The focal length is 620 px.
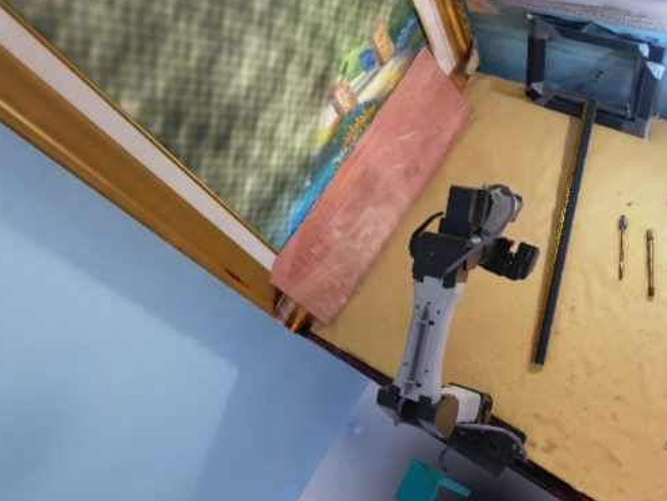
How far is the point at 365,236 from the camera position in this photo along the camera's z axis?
152.6 cm

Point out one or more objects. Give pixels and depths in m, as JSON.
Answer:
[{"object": "pink board", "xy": [334, 236], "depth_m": 1.472}, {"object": "teal stool", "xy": [422, 486], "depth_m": 1.708}]

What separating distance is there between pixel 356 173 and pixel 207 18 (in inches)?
22.41

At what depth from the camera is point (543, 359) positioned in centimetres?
131.2

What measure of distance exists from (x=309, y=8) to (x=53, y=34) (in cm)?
50.9

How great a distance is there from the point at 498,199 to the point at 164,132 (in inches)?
22.49

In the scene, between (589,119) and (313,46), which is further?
(589,119)

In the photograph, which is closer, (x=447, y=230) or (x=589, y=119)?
(x=447, y=230)

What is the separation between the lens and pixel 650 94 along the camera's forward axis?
4.443 feet

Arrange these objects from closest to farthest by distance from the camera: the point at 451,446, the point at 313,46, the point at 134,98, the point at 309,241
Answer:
the point at 134,98
the point at 313,46
the point at 451,446
the point at 309,241

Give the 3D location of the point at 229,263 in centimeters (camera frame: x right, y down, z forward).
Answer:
(-21.7, 2.7, 126.6)

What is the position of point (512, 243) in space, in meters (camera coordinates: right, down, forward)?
(0.286, -0.012, 1.023)

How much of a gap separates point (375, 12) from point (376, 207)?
0.45 metres

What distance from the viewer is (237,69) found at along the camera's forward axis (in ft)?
3.59

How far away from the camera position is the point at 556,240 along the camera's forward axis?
1.40m

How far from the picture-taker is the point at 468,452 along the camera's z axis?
1.29 meters

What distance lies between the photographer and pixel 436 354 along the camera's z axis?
90.1cm

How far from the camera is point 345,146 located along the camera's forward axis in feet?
4.68
